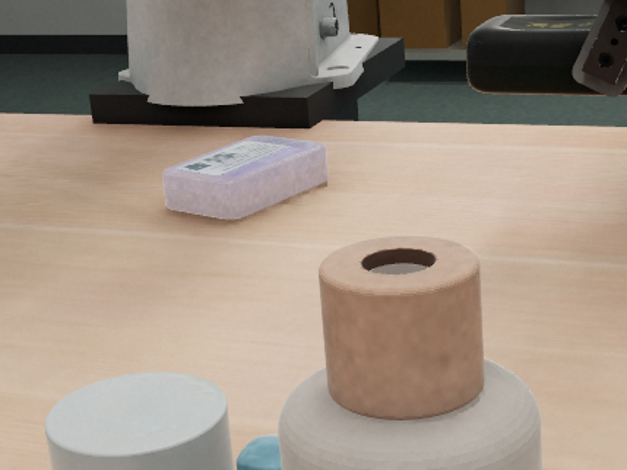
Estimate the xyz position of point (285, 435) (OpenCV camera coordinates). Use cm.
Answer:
(-0.6, 4.7, 30.9)

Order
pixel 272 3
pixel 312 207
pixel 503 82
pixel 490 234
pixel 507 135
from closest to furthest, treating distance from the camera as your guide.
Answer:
pixel 503 82
pixel 490 234
pixel 312 207
pixel 507 135
pixel 272 3

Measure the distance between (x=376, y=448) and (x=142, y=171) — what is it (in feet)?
1.797

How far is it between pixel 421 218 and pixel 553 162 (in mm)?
118

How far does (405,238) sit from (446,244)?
0.037ft

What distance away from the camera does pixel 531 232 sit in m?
0.657

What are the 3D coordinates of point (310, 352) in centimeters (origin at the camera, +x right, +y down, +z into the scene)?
(-0.1, 4.8, 54.0)

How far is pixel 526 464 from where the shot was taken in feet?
0.991

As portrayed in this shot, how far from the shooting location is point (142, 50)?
93.6cm

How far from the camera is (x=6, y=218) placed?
2.455 feet

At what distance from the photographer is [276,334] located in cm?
56.0

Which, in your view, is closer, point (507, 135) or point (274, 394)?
point (274, 394)

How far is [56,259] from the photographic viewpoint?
26.55 inches

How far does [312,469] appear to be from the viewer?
11.78 inches

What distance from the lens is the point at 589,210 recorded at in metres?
0.682

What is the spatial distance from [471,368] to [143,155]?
1.900 ft

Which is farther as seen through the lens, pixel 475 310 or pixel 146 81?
pixel 146 81
